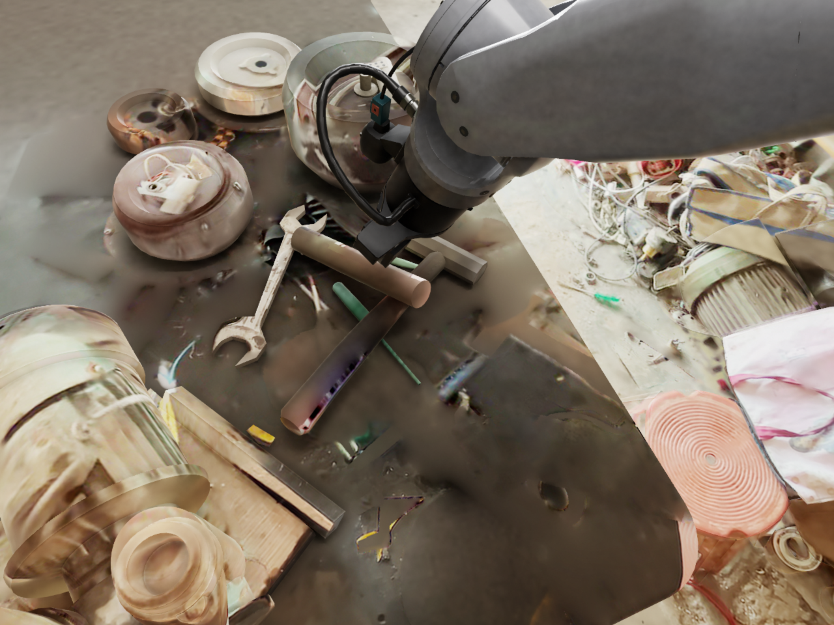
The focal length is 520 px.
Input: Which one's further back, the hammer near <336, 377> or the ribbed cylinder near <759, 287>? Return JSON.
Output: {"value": "ribbed cylinder"}
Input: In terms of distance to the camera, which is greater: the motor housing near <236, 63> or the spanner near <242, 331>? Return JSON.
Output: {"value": "motor housing"}
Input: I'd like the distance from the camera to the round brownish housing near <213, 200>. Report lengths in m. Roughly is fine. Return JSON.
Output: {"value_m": 0.61}
